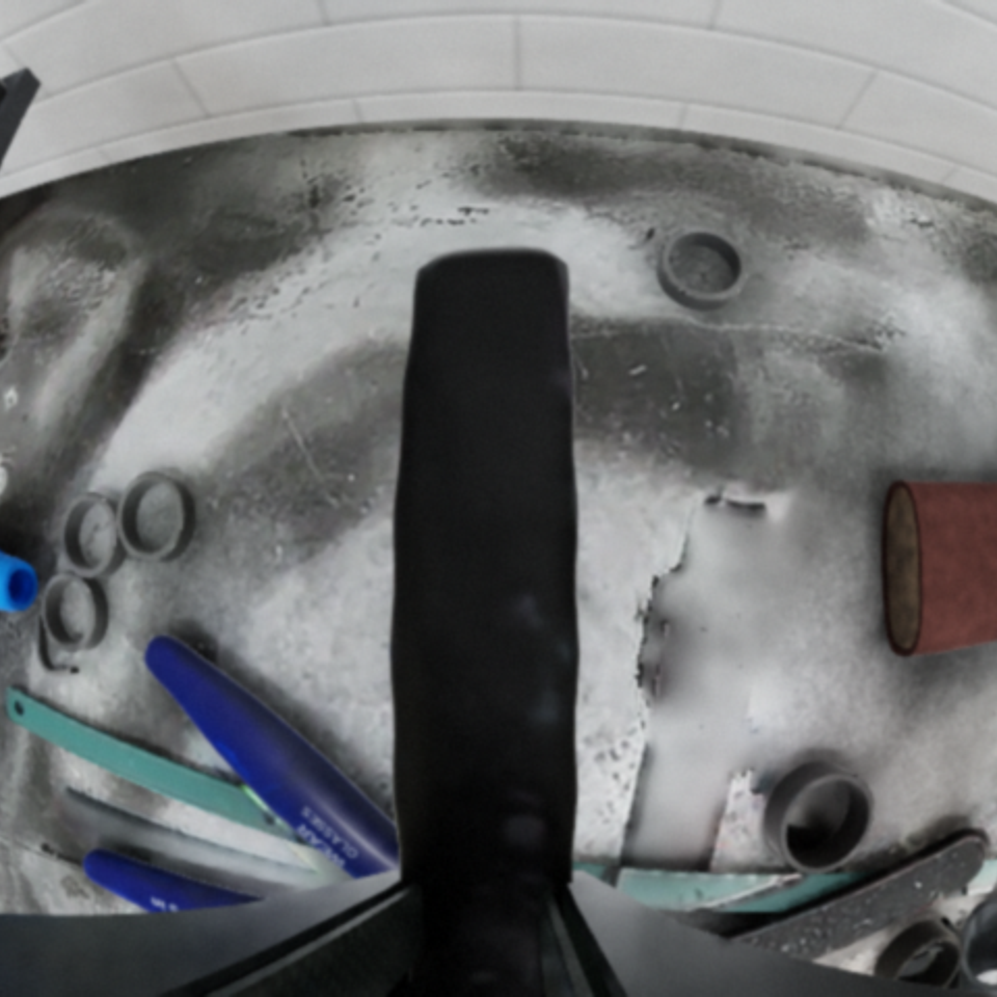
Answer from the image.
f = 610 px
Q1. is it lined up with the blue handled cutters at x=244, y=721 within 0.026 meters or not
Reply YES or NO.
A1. NO

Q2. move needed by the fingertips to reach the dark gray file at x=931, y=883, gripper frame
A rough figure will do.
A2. right: 0.11 meters, then down: 0.04 meters, then forward: 0.06 meters

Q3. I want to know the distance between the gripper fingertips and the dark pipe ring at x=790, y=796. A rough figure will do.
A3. 0.09 meters

